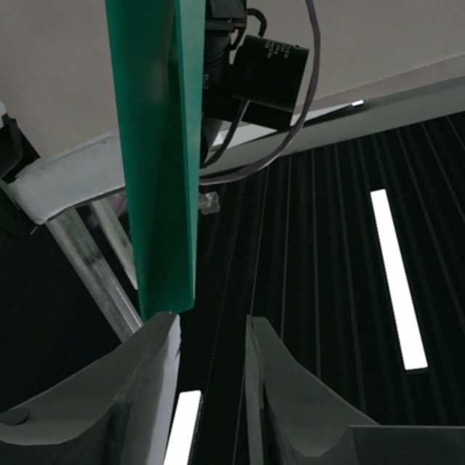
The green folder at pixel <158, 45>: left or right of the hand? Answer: left
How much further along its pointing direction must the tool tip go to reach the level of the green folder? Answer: approximately 92mm
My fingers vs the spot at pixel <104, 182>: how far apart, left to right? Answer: 142mm left
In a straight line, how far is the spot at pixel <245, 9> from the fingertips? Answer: approximately 300mm
